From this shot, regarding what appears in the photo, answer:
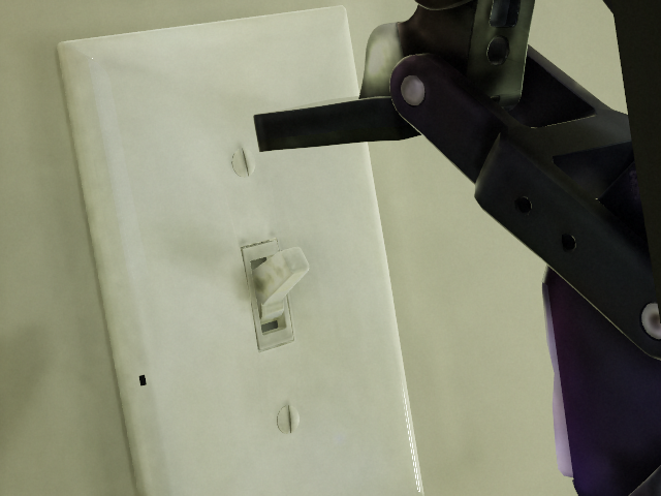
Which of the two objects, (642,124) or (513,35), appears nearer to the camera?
(642,124)

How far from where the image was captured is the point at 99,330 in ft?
1.091

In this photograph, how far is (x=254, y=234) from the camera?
35.5cm

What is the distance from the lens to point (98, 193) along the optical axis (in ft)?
1.078

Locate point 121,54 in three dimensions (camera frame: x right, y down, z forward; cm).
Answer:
(-4.4, -4.1, 33.1)

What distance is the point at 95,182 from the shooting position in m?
0.328

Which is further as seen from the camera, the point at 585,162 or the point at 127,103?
the point at 127,103

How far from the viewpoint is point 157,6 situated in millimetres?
345

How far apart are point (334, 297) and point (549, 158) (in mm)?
141

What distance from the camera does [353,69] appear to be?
377mm

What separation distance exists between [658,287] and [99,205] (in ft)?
0.718

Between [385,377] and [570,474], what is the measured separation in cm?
13.6

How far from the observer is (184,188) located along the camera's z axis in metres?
0.342

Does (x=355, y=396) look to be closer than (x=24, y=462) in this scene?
No

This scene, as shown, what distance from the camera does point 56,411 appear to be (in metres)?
0.325

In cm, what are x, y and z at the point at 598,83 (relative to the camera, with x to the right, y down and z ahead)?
(7.7, -4.7, 44.7)

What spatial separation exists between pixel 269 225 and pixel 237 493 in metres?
0.061
